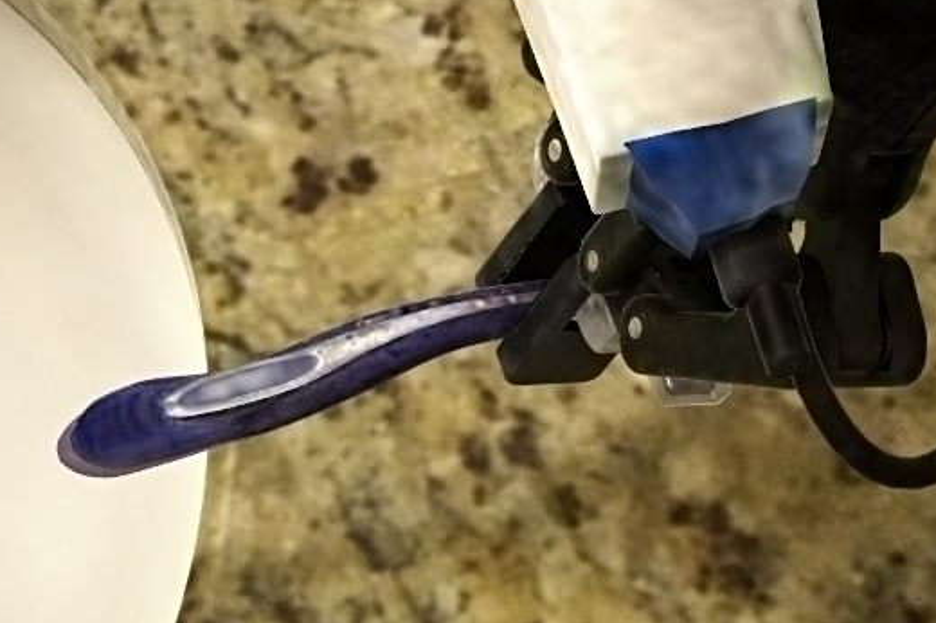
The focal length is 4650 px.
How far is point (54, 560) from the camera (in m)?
1.05
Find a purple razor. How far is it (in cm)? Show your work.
Pixel: (267, 391)
Edges: (296, 343), (316, 413)
Apparent span = √((316 - 296)² + (413 - 343)²) = 73 px
Physical span ≈ 1.4 cm
Distance = focal length × physical span / apparent span = 4650 × 1.4 / 73 = 89.2 cm
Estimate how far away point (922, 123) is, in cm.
78.8
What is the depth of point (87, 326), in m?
1.05
